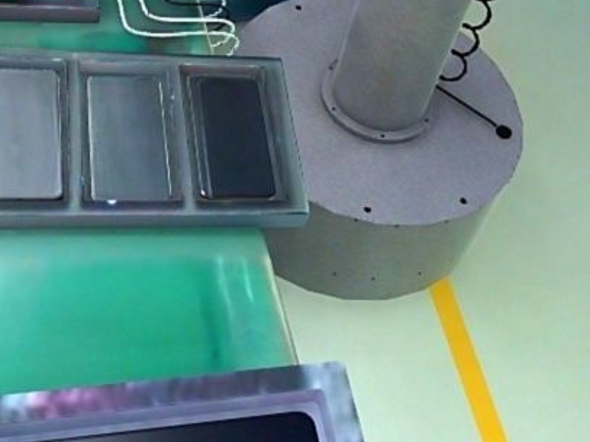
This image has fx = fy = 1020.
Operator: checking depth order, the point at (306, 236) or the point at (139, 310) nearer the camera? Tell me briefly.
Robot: The point at (139, 310), I think.
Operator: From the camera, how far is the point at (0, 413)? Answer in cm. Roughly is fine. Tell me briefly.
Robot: Roughly 51 centimetres.
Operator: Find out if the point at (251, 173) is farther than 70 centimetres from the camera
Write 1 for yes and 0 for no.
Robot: 1
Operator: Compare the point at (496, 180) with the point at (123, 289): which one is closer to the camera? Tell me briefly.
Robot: The point at (123, 289) is nearer the lens.
